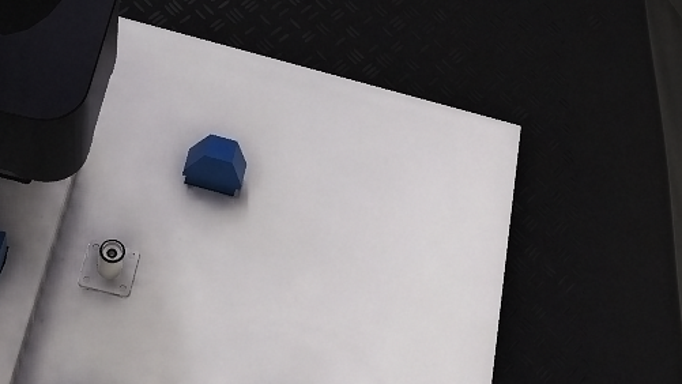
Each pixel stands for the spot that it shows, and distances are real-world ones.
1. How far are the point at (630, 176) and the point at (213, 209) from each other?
17.1 cm.
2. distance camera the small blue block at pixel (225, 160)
42.9 cm.
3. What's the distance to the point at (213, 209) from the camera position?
44.9 cm.
